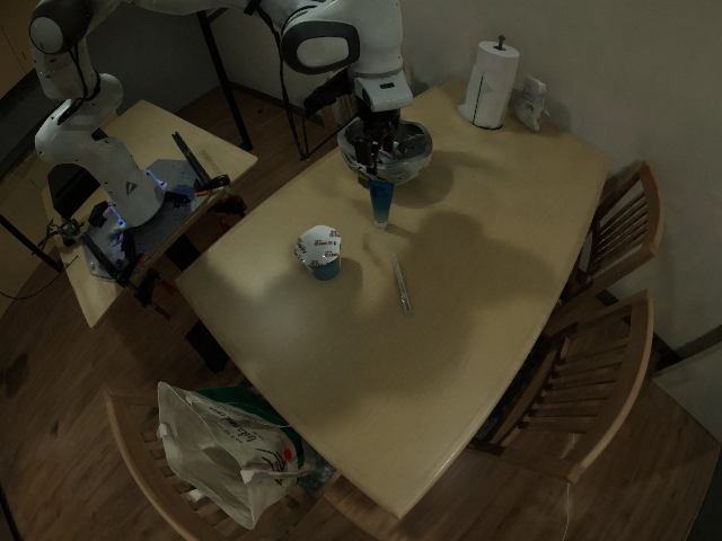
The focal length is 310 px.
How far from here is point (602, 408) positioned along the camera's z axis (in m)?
0.444

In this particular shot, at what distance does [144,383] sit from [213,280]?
1165mm

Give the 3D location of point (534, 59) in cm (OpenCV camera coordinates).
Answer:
(65.7, -80.2, 86.4)

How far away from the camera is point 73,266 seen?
70.7 centimetres

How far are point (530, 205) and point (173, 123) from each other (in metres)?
1.352

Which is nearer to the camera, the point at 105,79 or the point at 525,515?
the point at 105,79

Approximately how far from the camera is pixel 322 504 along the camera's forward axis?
1038 mm

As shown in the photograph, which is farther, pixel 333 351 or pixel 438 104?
pixel 438 104

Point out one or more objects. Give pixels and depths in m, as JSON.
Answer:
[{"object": "white packet", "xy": [531, 102], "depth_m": 0.851}, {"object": "blue tube", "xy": [381, 214], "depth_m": 0.695}, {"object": "wooden chair", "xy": [172, 508], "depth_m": 0.367}, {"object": "tote bag", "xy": [237, 454], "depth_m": 0.468}, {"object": "white paper towel roll", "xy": [489, 67], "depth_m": 0.739}]

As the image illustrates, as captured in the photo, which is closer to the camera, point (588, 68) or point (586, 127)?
point (588, 68)

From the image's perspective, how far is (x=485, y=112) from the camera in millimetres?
876

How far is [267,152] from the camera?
2120mm

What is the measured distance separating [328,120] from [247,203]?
1.037 meters

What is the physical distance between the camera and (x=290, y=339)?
619 millimetres

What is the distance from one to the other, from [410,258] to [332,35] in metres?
0.488

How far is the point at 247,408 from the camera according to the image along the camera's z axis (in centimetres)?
65.8

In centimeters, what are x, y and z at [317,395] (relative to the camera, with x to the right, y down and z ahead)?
(-8.3, 23.8, 56.1)

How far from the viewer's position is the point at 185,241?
88.8 cm
